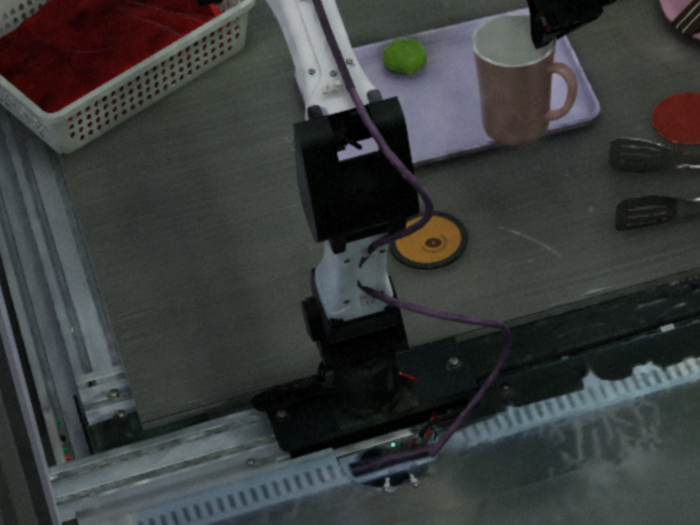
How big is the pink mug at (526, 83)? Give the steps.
True span ≈ 12.9 cm
Edges: (518, 14), (534, 141)
Span in the image = √((534 − 518)² + (141 − 14)²) = 128 px
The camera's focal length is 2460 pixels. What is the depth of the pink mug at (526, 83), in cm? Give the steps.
Distance from the camera = focal length × true span / span in the image = 2460 × 12.9 / 128 = 247.9 cm
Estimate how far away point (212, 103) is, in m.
2.754
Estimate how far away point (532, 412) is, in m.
2.375
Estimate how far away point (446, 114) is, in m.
2.700
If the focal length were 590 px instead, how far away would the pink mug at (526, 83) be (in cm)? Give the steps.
Distance from the camera = focal length × true span / span in the image = 590 × 12.9 / 128 = 59.5 cm
